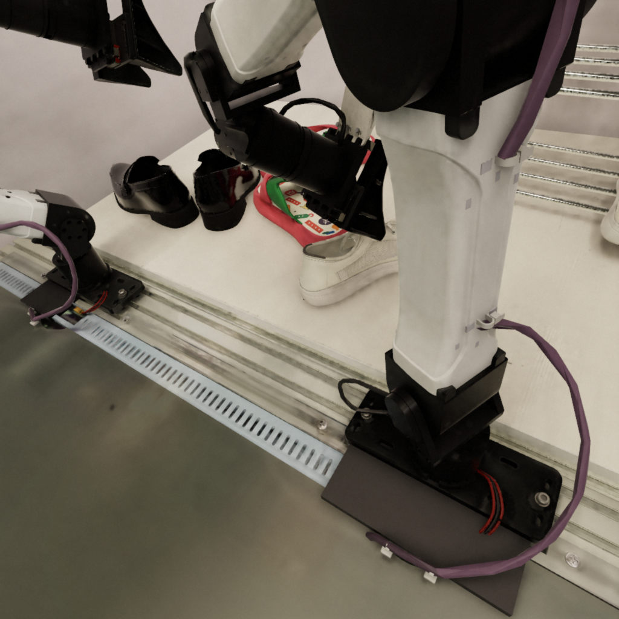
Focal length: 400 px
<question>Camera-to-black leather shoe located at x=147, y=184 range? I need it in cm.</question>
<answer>74.3 cm</answer>
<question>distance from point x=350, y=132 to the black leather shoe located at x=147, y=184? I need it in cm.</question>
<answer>46.7 cm</answer>
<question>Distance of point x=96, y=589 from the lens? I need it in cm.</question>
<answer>37.9 cm</answer>
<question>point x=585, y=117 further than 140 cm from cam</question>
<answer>no</answer>
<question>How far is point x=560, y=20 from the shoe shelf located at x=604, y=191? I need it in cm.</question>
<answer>63.7 cm</answer>
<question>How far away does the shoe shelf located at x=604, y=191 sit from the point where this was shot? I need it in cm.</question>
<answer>63.9 cm</answer>
